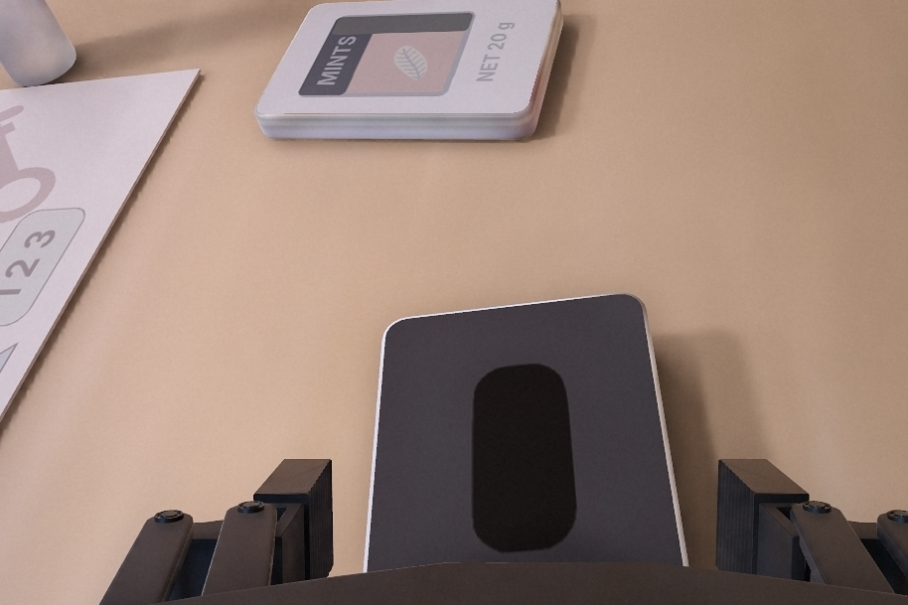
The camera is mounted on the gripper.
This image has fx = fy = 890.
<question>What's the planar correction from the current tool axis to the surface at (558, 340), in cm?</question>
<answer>It's 0.9 centimeters right and 2.3 centimeters up.</answer>
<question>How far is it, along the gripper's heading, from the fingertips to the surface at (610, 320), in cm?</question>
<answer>Approximately 4.7 centimeters.</answer>
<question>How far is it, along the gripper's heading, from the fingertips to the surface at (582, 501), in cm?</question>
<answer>Approximately 1.8 centimeters.</answer>
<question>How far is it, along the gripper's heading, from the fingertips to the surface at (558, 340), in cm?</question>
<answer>Approximately 4.6 centimeters.</answer>
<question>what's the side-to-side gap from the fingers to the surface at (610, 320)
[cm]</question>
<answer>It's 2.0 centimeters right.</answer>
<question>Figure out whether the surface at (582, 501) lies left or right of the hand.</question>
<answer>Going by the photo, right.</answer>
